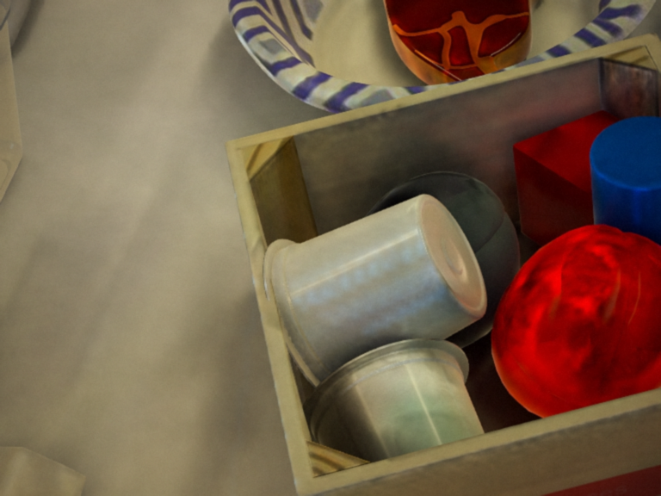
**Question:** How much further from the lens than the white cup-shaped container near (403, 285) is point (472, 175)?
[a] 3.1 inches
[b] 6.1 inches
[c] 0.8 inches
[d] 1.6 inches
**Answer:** a

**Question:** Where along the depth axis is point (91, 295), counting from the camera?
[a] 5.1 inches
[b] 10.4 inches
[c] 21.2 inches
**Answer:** c

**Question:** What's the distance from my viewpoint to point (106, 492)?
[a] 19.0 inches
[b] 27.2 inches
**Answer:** a

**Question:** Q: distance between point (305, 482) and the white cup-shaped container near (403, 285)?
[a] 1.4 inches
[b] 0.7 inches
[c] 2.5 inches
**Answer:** c

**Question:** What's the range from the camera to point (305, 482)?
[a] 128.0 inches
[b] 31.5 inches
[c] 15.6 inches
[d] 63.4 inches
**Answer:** c

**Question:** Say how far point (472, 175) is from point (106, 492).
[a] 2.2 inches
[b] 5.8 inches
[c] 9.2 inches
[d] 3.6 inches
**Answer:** b

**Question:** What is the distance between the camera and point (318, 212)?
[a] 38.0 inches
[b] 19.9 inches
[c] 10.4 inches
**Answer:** b

